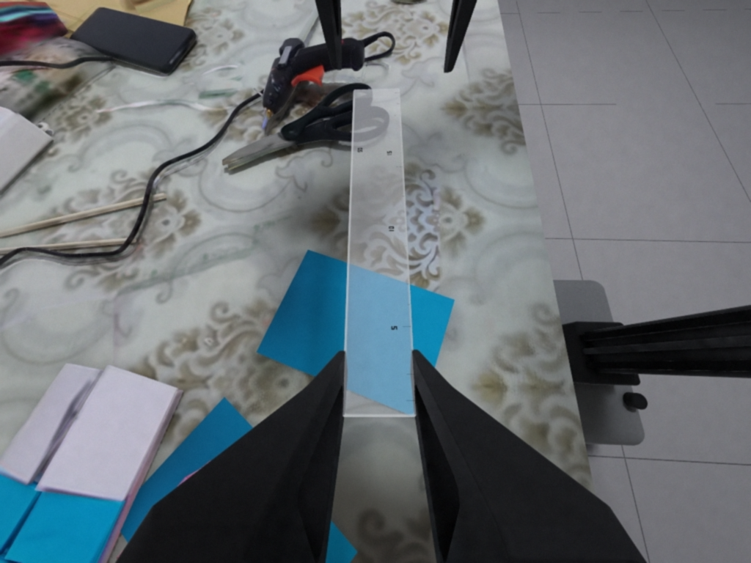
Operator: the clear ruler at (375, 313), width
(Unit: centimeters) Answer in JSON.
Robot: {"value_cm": 3.0}
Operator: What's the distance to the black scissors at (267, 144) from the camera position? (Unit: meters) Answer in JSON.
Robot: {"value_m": 0.281}
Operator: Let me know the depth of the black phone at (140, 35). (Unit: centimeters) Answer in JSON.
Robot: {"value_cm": 35.0}
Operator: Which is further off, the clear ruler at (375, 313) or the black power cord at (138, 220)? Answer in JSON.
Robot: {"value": "black power cord"}
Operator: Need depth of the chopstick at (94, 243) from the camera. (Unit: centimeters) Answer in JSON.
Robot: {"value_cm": 25.4}
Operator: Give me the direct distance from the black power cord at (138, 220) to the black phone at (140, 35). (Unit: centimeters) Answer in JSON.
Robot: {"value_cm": 31.5}
